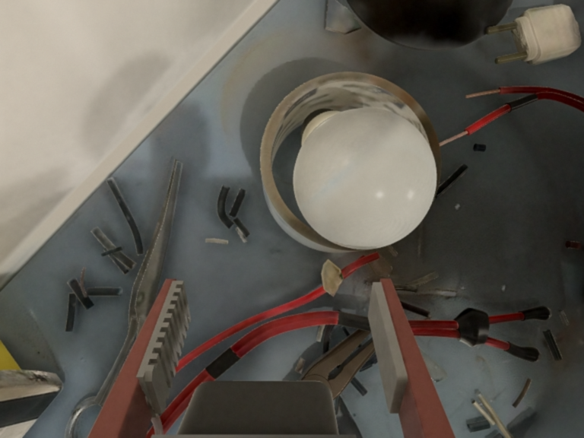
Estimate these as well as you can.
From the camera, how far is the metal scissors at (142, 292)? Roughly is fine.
21cm
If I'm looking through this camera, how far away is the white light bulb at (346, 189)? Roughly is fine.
14cm
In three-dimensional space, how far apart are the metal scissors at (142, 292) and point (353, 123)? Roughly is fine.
14cm
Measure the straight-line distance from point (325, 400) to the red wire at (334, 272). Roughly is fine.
15cm
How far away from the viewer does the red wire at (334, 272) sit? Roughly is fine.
21cm
